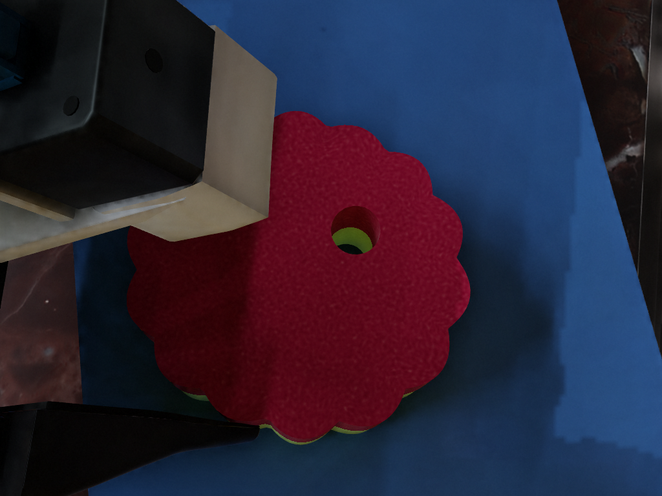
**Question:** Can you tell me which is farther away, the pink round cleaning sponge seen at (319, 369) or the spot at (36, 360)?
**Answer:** the spot at (36, 360)

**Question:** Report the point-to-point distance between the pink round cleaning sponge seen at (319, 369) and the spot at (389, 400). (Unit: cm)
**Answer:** 2 centimeters

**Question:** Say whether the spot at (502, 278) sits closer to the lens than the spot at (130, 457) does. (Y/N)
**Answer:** N

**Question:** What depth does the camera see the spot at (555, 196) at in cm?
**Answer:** 28 centimeters

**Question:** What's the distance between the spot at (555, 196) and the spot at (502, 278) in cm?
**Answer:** 4 centimeters

